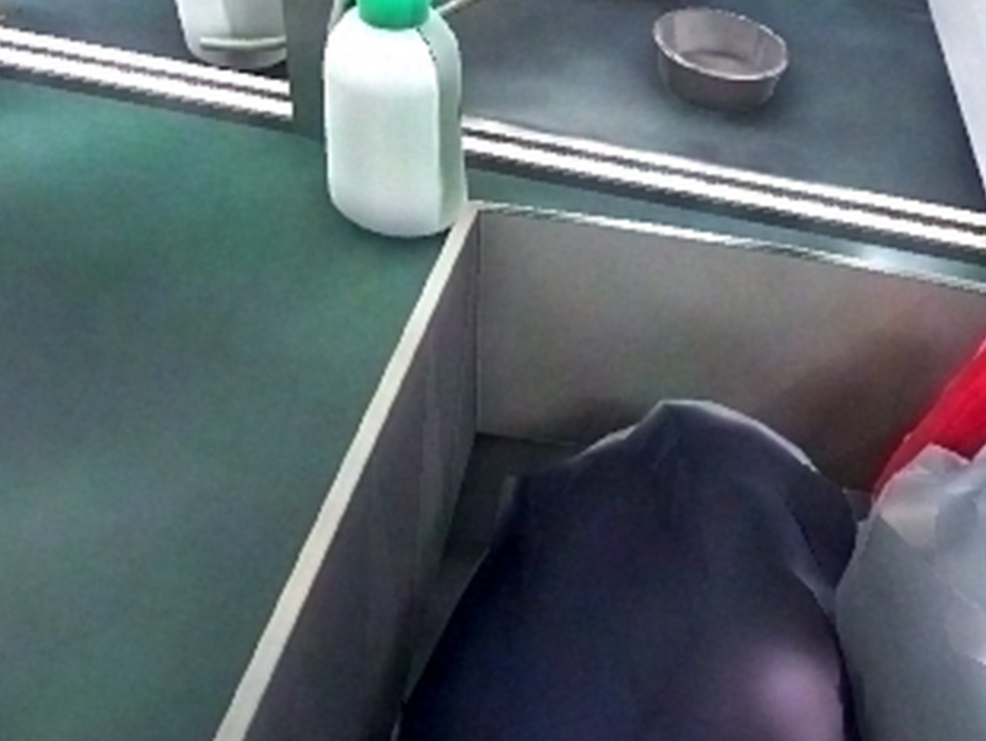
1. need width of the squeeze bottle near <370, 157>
To fit around the squeeze bottle near <370, 157>, the fingers should spread 0.056 meters.
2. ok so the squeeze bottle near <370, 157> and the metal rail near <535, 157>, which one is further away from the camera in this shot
When the squeeze bottle near <370, 157> and the metal rail near <535, 157> are compared by camera distance, the farther is the metal rail.
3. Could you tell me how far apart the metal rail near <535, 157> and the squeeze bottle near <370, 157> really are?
The actual distance between the metal rail near <535, 157> and the squeeze bottle near <370, 157> is close to 0.105 meters.
